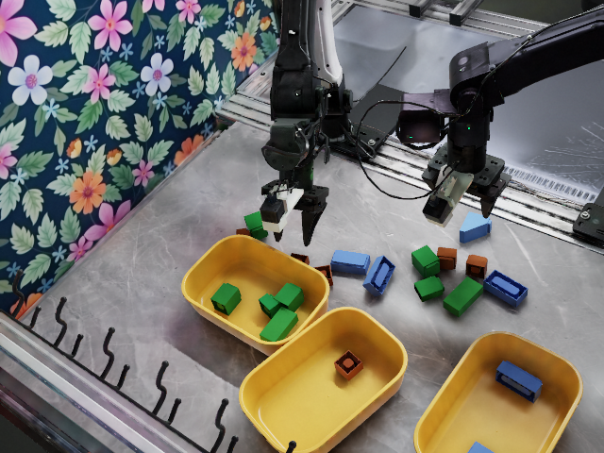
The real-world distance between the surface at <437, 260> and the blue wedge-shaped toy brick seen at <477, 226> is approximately ten centimetres.
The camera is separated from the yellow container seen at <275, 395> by one hundred eleven centimetres.
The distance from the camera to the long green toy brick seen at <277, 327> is one hundred sixteen centimetres.
